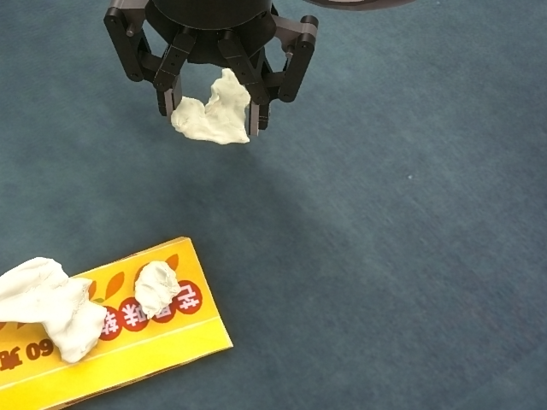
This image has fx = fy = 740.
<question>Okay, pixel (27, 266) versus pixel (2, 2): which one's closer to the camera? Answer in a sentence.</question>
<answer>Pixel (27, 266) is closer to the camera.</answer>
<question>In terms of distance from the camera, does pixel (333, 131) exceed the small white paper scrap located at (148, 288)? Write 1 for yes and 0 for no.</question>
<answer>1</answer>
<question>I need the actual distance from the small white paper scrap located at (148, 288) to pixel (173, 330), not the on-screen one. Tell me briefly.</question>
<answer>Somewhere around 1.2 inches.</answer>
